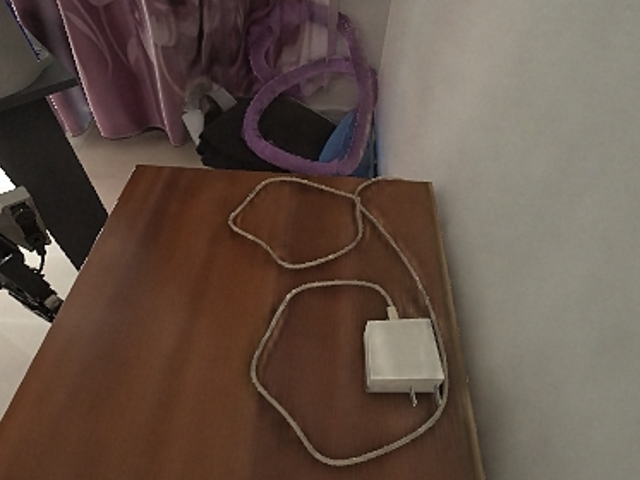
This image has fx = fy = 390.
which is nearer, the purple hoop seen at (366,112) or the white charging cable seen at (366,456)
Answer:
The white charging cable.
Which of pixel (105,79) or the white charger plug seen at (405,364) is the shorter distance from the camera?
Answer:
The white charger plug seen at (405,364).
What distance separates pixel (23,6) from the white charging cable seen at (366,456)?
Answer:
About 46.7 in.
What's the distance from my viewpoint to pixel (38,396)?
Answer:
About 11.5 in.
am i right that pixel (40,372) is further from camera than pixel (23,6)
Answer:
Nope.
